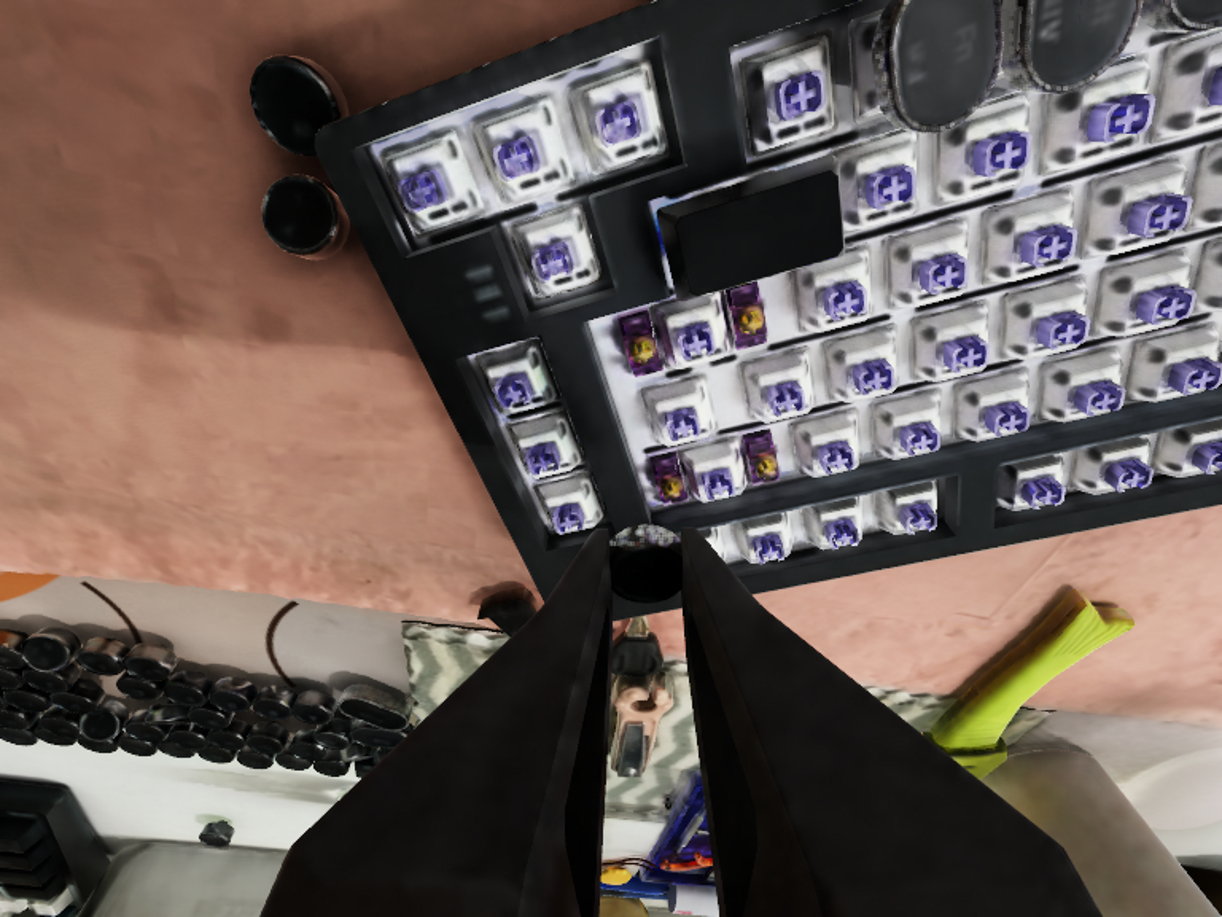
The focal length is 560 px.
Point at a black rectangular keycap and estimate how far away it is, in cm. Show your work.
Location: (716, 231)
Endpoints: (666, 253), (841, 203)
Size in the image = √((841 - 666)² + (253 - 203)²) = 182 px
Real size ≈ 3.0 cm
Depth = focal length × real size / size in the image = 560 × 3.0 / 182 = 9.2 cm
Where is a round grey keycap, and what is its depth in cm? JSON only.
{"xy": [952, 61], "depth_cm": 8.6}
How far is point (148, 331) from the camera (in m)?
0.148
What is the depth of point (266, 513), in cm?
18.4
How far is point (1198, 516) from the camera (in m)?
0.183
